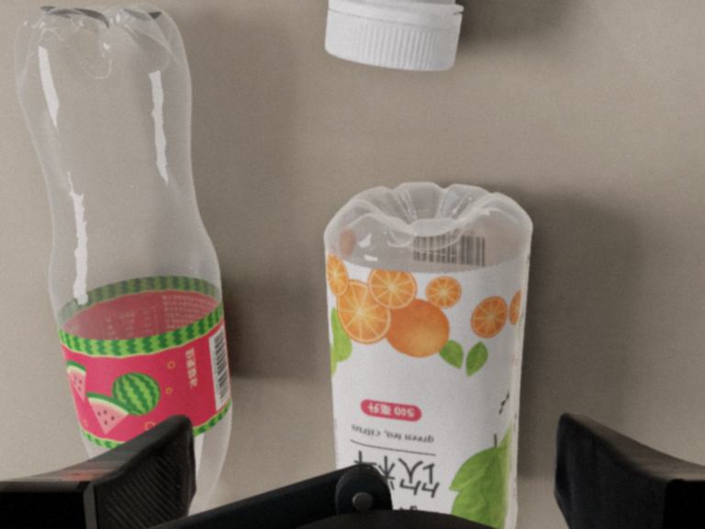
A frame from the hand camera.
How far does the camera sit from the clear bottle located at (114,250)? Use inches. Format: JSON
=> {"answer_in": 10.3}
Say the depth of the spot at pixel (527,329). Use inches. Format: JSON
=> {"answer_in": 11.1}
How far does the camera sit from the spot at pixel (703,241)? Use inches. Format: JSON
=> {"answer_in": 9.9}
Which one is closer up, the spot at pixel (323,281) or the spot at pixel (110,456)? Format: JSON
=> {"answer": "spot at pixel (110,456)"}
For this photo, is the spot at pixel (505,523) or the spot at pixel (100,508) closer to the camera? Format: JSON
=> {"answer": "spot at pixel (100,508)"}
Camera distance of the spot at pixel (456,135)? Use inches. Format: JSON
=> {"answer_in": 10.5}
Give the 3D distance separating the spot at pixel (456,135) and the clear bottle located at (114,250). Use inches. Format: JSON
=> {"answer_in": 4.9}
